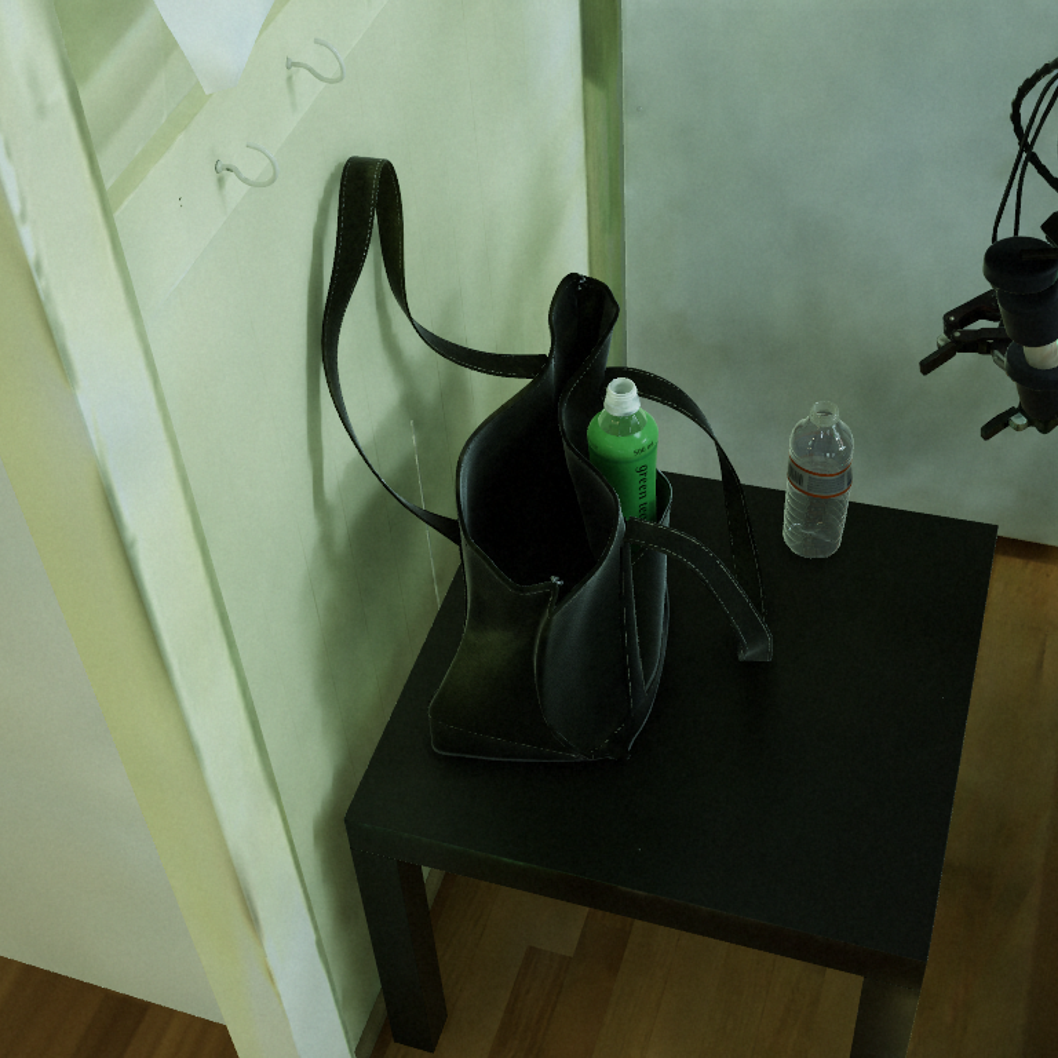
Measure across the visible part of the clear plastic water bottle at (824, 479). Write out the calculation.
Actual size: about 6.5 cm
Edges: (788, 477), (852, 481)
Size in the image = sqrt((852 - 788)^2 + (481 - 477)^2) = 64 px
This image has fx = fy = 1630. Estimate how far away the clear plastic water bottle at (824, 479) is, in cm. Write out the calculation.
Depth = focal length * actual size / size in the image = 1630 * 6.5 / 64 = 165.5 cm
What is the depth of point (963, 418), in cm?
217.7
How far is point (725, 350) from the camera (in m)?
2.242
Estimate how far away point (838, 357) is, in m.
2.182
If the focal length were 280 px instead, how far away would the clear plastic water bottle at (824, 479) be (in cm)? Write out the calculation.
Depth = focal length * actual size / size in the image = 280 * 6.5 / 64 = 28.4 cm
